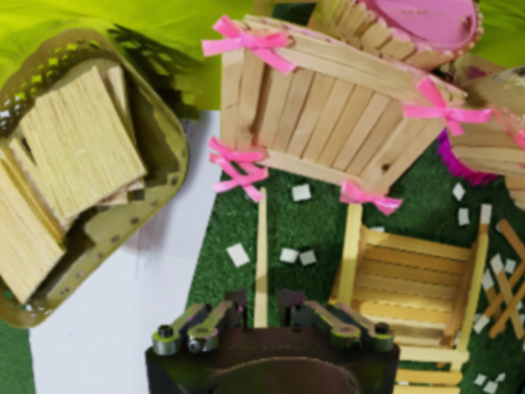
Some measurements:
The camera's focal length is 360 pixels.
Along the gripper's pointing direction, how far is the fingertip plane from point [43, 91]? 95 millimeters
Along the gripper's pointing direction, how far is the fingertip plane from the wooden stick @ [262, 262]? 8 millimeters
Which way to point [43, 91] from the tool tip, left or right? Left
